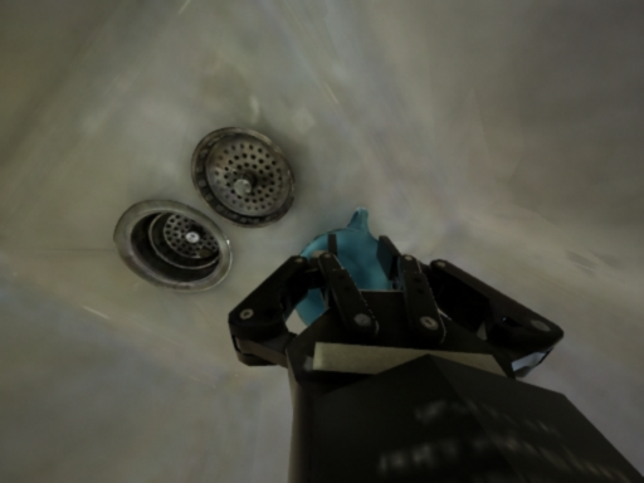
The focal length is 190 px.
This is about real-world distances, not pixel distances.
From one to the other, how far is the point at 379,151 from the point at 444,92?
0.239ft

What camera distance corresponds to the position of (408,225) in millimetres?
226

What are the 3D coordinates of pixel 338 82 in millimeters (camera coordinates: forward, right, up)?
(157, 14, 133)

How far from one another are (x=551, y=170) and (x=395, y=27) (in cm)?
11.7

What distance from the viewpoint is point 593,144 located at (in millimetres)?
74

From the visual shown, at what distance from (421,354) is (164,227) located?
0.297 meters

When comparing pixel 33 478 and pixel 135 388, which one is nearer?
pixel 33 478

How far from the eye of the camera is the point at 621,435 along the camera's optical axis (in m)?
0.099

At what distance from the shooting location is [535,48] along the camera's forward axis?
7.0cm

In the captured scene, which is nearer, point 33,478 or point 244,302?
point 244,302

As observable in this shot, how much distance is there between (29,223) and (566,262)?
43.4 cm

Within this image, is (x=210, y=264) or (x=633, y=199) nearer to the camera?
(x=633, y=199)

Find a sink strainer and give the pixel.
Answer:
[250,174]

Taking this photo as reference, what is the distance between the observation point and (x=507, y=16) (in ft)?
0.232

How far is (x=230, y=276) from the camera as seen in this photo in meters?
0.233

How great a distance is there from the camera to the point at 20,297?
18.7 cm

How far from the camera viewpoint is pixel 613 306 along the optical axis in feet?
0.357

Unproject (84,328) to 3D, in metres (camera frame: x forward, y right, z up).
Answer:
(0.208, -0.264, -0.097)
